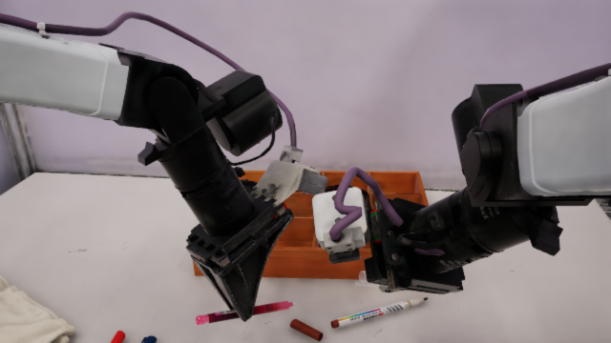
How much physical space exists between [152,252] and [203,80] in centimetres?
35.8

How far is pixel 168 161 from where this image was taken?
18.60 inches

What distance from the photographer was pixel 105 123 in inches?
41.84

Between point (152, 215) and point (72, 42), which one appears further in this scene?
point (152, 215)

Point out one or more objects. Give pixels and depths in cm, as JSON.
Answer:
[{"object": "white pen", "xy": [343, 321], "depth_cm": 62.8}, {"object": "red pen", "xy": [203, 318], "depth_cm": 52.3}, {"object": "brown pen cap", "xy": [314, 334], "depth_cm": 60.9}]

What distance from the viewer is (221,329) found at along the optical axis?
63.7cm

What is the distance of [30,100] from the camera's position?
379mm

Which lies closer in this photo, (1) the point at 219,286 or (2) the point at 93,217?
(1) the point at 219,286

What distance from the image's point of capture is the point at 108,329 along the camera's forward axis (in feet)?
2.110

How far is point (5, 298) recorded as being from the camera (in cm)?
67.3

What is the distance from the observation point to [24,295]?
676mm

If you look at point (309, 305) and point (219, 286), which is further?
point (309, 305)

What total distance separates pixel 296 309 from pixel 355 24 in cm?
50.6

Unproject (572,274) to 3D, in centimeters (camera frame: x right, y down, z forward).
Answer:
(37.3, 14.5, 71.5)

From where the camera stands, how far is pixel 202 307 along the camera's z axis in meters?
0.676

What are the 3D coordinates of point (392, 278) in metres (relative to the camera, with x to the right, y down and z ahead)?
(0.071, 0.087, 0.415)

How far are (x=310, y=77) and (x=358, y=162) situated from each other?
0.191 metres

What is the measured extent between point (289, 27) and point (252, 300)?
54.6 centimetres
